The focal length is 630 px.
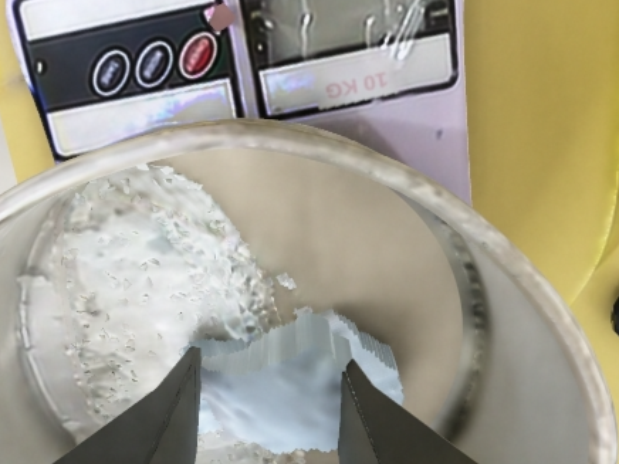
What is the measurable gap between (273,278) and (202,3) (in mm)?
98

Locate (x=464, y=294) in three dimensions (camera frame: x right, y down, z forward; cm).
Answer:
(5.8, 2.3, 23.8)

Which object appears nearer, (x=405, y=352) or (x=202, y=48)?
(x=202, y=48)

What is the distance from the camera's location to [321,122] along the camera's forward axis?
0.225 meters

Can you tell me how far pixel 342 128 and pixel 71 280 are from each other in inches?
4.44

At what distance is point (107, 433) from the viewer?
0.123 metres

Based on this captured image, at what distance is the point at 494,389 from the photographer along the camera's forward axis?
9.19 inches

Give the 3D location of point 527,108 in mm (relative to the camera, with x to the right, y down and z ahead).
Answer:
(84, -48, 252)

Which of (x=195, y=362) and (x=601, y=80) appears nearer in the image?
(x=195, y=362)

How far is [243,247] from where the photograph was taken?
22.4 centimetres

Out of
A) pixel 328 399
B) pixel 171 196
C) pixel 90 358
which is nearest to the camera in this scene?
pixel 328 399

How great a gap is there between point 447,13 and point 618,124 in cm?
9.0

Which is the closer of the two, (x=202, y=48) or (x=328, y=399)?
(x=328, y=399)

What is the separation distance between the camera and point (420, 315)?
24.1 centimetres

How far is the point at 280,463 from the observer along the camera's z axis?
262 mm

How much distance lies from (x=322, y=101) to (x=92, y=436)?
0.141m

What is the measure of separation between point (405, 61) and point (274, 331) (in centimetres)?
10.7

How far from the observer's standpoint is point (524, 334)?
19.6 centimetres

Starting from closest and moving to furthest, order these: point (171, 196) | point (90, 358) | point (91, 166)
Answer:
point (91, 166), point (171, 196), point (90, 358)

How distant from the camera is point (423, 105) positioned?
225 mm

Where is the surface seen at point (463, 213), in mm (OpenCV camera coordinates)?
(33, -4, 139)

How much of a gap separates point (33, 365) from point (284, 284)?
10.5 centimetres

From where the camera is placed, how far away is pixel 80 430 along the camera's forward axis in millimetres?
254
